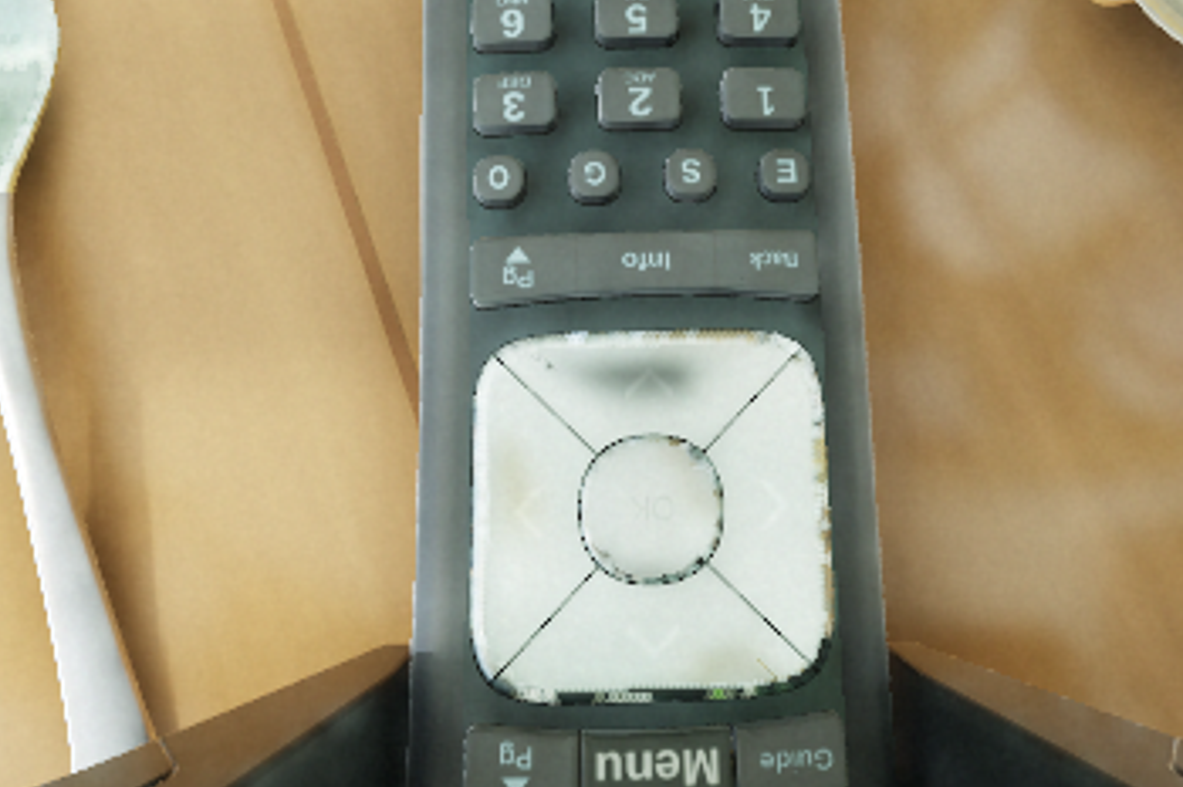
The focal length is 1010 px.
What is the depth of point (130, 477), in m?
0.13
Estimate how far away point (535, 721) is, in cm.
9.3
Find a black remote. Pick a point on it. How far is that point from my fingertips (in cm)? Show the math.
Where the fingertips would meet: at (670, 674), depth ≈ 11.0 cm
Black remote: at (684, 694), depth ≈ 9.2 cm
Ahead = object depth - fingertip depth = 9.2 - 11.0 = -1.8 cm
Right of the fingertips ≈ 0.0 cm
Down from the fingertips ≈ -0.5 cm
Distance = sqrt(ahead^2 + right^2 + down^2) = sqrt((-1.8)^2 + 0.0^2 + (-0.5)^2) = 1.9 cm
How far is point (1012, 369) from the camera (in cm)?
13.7
